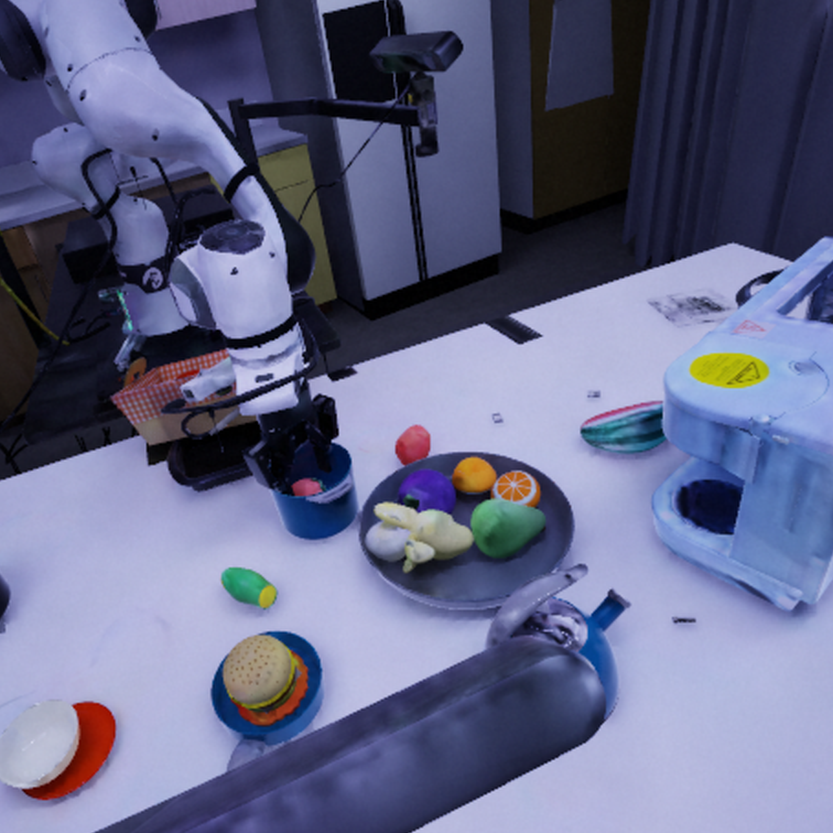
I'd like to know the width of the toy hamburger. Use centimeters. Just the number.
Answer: 8.2
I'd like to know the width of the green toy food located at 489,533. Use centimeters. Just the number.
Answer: 8.5
